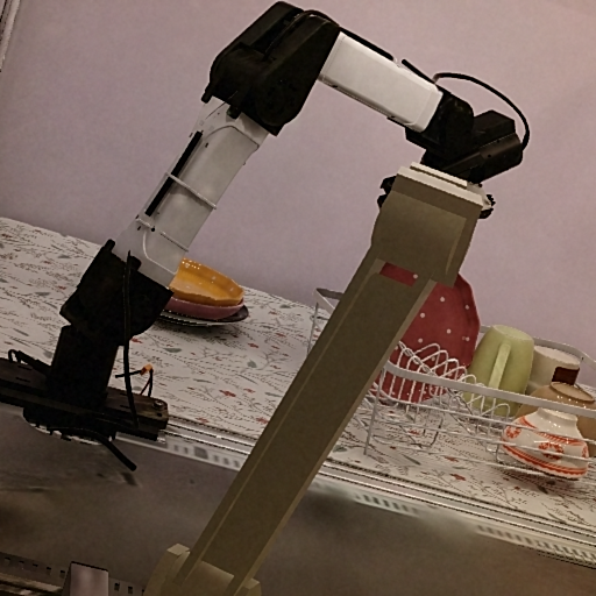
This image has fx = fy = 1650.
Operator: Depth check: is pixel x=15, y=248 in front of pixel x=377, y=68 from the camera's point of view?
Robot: No
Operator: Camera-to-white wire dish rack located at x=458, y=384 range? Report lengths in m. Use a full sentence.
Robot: Seen from the camera, the white wire dish rack located at x=458, y=384 lies at a depth of 1.86 m.
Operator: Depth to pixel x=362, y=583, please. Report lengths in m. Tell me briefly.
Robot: The depth of pixel x=362, y=583 is 1.51 m.
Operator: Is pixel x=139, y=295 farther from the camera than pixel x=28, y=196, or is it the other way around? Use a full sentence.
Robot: Of pixel x=139, y=295 and pixel x=28, y=196, the one sitting further away is pixel x=28, y=196.
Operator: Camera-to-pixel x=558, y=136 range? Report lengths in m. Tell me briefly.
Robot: Pixel x=558, y=136 appears at a camera distance of 2.53 m.
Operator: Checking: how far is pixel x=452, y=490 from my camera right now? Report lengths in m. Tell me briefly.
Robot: The depth of pixel x=452, y=490 is 1.87 m.
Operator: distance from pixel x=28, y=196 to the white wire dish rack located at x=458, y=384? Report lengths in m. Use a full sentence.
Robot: Measured point to point, pixel x=28, y=196 and the white wire dish rack located at x=458, y=384 are 0.88 m apart.
